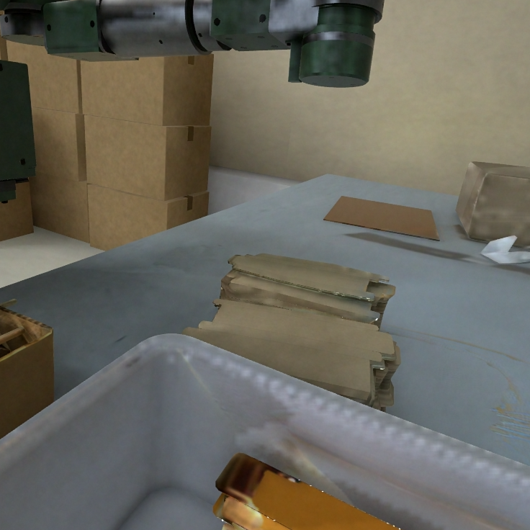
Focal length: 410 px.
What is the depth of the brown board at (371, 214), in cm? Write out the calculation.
Real size ≈ 23.9 cm
Endpoints: (332, 207), (435, 226)
Size in the image = sqrt((435 - 332)^2 + (226 - 207)^2) = 105 px
Depth = focal length * real size / size in the image = 410 * 23.9 / 105 = 93.3 cm
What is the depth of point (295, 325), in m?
0.29
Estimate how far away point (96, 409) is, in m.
0.19
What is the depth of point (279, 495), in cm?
19.3
